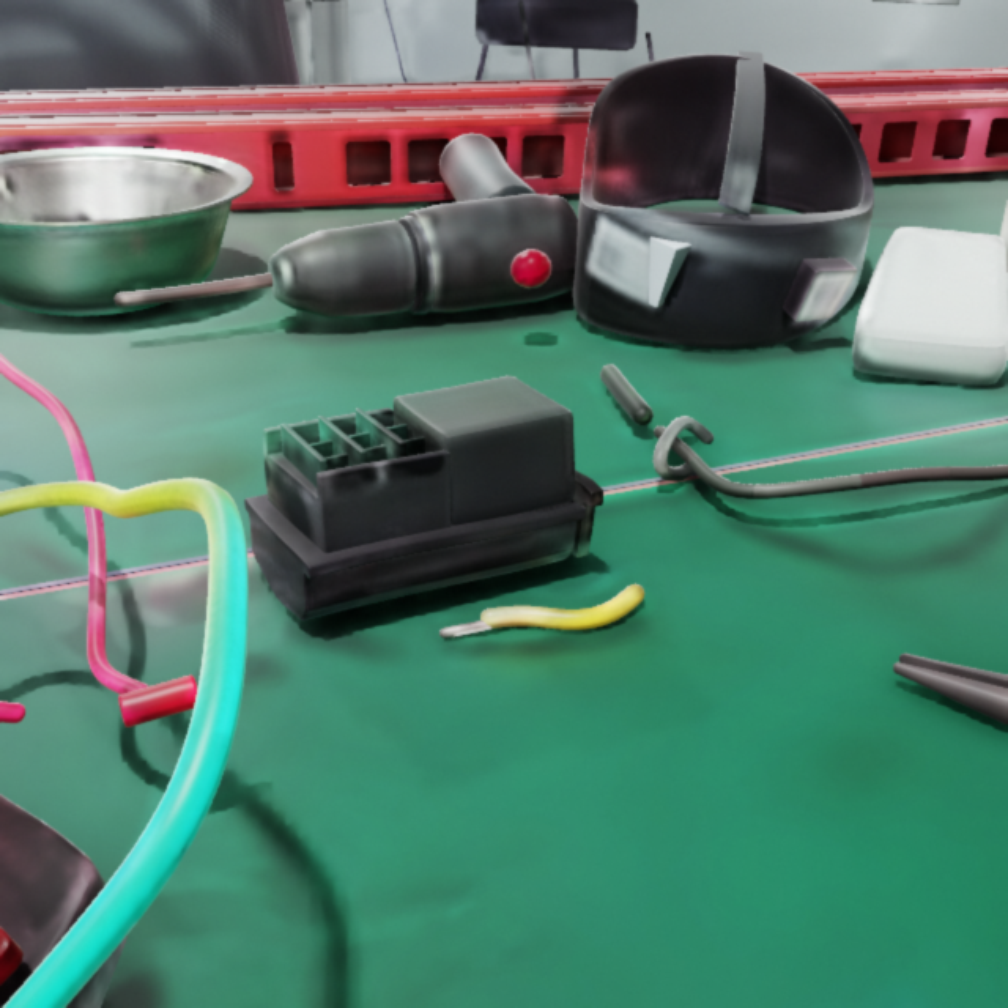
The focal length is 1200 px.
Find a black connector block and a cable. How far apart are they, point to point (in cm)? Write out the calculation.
Black connector block: pixel (370, 473), depth ≈ 33.0 cm
Cable: pixel (742, 489), depth ≈ 40.5 cm
Difference across the image ≈ 11.7 cm
Depth difference = 40.5 − 33.0 = 7.5 cm
Distance = √(difference across the image² + depth difference²) = √(11.7² + 7.5²) = 13.9 cm
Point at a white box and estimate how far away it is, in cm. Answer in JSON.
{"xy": [958, 337], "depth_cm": 51.6}
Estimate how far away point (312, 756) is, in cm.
29.9
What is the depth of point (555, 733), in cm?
31.0
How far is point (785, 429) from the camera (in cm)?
48.2
